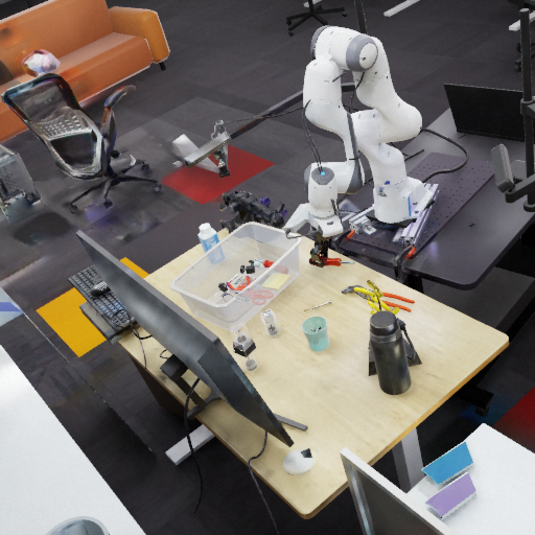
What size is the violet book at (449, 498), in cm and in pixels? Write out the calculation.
Physical size ≈ 11.3 cm
Endpoints: (434, 509), (472, 482)
Size in pixels = √((472 - 434)² + (509 - 482)²) = 47 px
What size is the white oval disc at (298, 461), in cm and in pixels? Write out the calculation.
Physical size ≈ 7.6 cm
Endpoints: (283, 464), (313, 460)
Size in pixels = √((313 - 283)² + (464 - 460)²) = 30 px
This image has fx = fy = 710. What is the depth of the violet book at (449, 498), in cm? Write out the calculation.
Distance from the camera = focal length × physical size / size in pixels = 710 × 11.3 / 47 = 170.7 cm
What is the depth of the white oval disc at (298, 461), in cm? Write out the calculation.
Distance from the camera = focal length × physical size / size in pixels = 710 × 7.6 / 30 = 179.9 cm
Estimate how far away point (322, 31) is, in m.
2.06
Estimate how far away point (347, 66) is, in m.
2.00
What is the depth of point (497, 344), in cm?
191.7
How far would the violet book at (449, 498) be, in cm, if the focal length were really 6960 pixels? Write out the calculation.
Distance from the camera = focal length × physical size / size in pixels = 6960 × 11.3 / 47 = 1673.4 cm
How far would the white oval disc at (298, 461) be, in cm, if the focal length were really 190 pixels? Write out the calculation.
Distance from the camera = focal length × physical size / size in pixels = 190 × 7.6 / 30 = 48.1 cm
